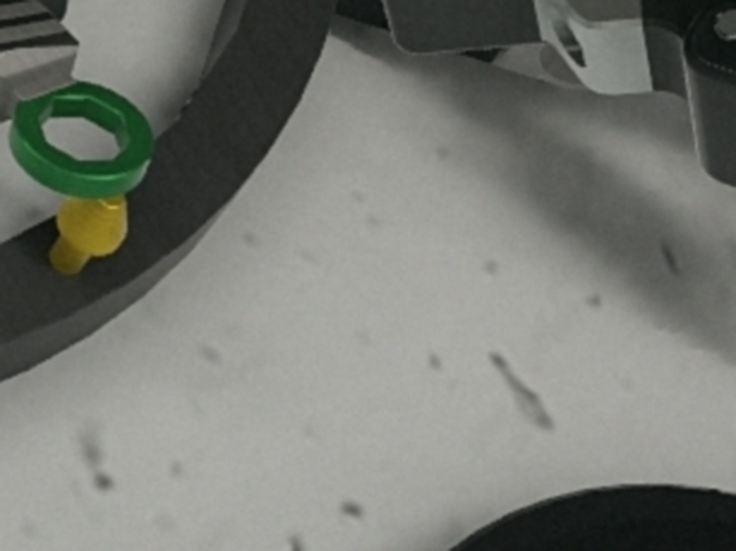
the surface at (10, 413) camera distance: 17.0 inches
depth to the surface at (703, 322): 19.5 inches
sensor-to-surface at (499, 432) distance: 18.3 inches
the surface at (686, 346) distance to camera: 19.3 inches
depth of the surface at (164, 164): 17.5 inches
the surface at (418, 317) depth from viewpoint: 18.5 inches
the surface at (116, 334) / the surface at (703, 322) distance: 3.8 inches
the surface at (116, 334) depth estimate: 17.5 inches
